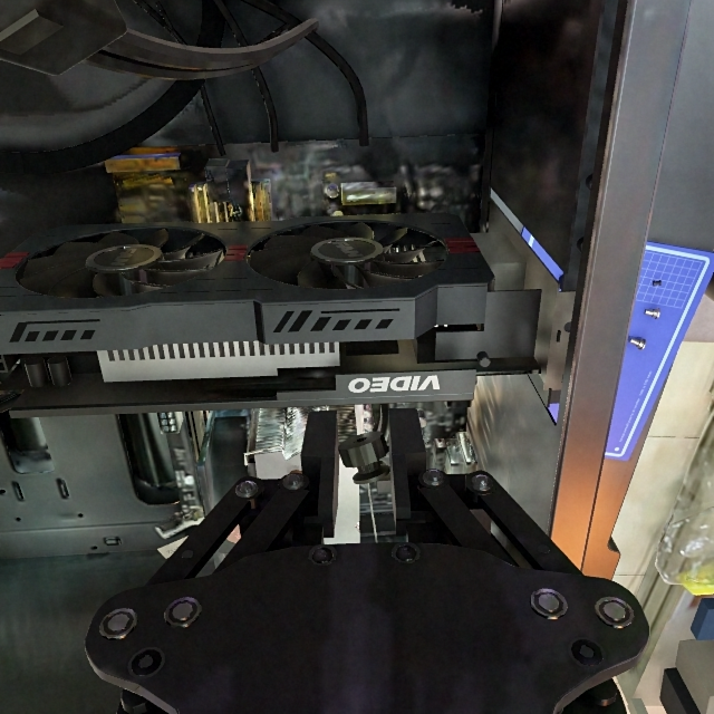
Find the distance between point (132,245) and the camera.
10.6 inches
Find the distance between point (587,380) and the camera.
7.0 inches
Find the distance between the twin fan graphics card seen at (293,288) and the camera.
8.9 inches
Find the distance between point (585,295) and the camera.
6.6 inches
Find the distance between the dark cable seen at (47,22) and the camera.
2.3 inches
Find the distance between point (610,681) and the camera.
4.7 inches
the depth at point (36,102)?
11.4 inches
